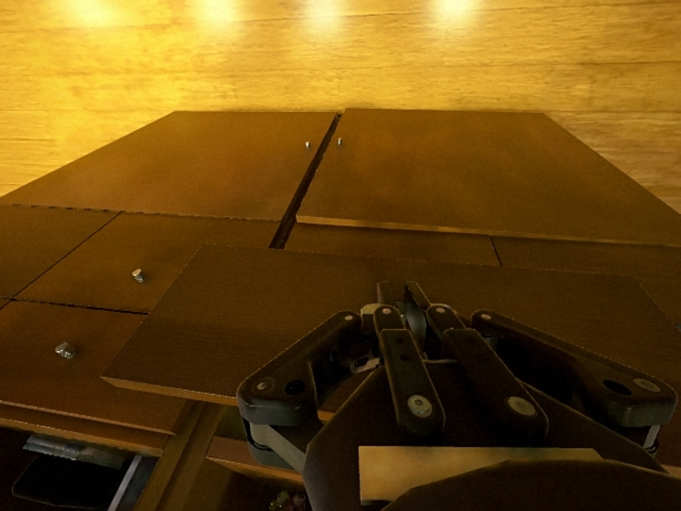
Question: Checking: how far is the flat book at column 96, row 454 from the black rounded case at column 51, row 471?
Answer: approx 48 mm

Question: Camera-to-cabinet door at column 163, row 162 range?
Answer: 720 mm from the camera.

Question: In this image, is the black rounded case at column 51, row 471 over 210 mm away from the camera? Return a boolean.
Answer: True

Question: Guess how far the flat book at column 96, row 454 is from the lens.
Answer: 412 mm, roughly.

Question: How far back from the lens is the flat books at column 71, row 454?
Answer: Around 388 mm.

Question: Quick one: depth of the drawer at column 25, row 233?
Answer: Somewhere near 505 mm.

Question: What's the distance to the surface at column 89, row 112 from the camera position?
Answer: Maybe 1177 mm.

